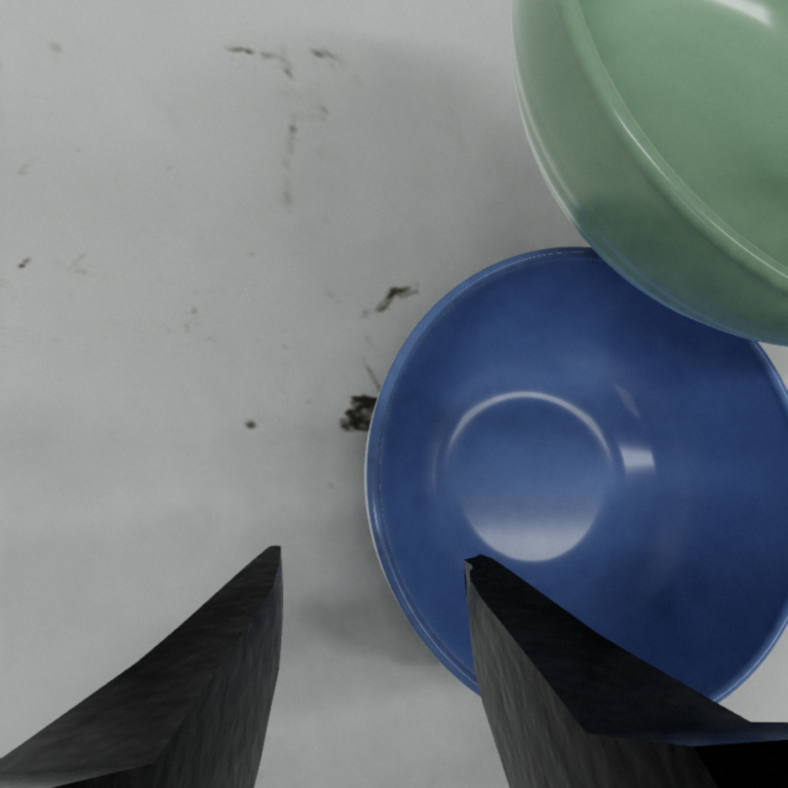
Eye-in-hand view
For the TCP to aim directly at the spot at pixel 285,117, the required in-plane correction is 0.029 m to the left and 0.104 m up.
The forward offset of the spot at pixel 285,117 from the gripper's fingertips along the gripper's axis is 0.144 m.
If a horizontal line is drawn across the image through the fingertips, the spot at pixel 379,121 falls above it.
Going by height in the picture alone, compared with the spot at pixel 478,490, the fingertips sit lower.
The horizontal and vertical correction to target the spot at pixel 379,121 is 0.006 m to the right and 0.104 m up.
